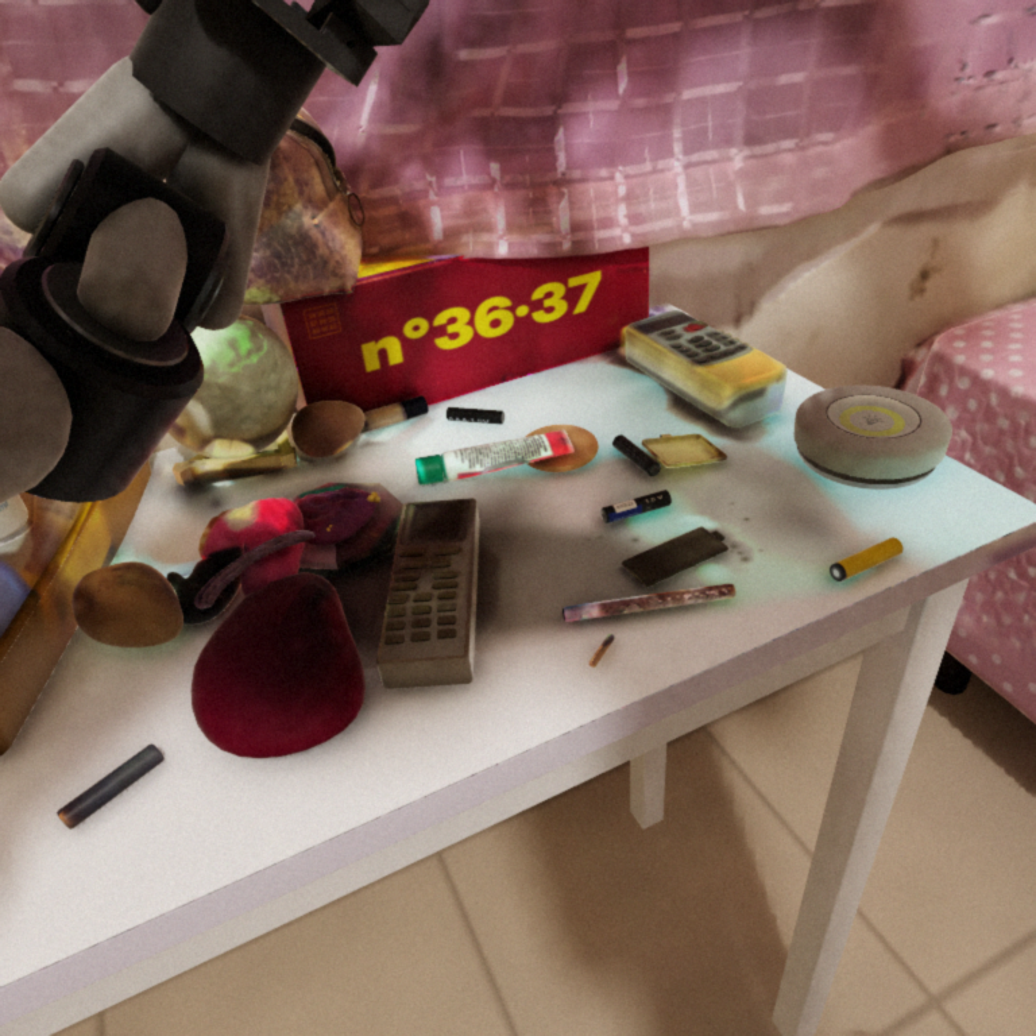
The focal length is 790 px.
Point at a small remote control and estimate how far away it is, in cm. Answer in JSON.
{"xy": [439, 652], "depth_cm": 38.3}
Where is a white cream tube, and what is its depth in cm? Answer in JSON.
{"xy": [521, 455], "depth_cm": 52.6}
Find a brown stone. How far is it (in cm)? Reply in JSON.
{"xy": [119, 607], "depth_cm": 40.9}
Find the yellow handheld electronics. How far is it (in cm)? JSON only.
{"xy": [660, 346], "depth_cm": 60.5}
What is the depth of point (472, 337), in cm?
61.1
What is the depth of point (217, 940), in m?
0.377
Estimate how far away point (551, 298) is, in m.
0.624
